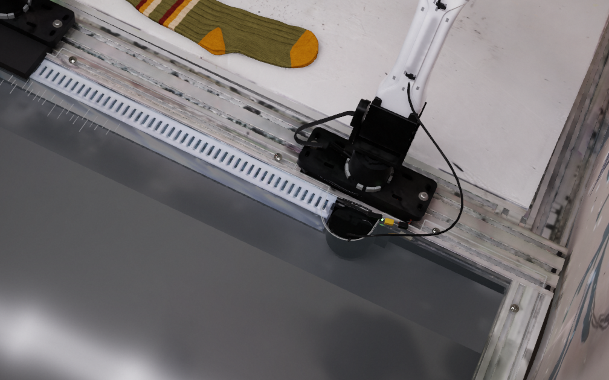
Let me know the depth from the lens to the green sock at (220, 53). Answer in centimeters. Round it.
about 136 cm
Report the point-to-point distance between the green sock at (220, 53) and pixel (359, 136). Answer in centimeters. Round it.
about 30 cm
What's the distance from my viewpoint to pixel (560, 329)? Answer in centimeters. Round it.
about 114 cm
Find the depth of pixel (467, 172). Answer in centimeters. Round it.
about 132 cm
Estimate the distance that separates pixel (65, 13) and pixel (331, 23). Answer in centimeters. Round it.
about 42 cm
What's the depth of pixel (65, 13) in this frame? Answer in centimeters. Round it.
about 133 cm
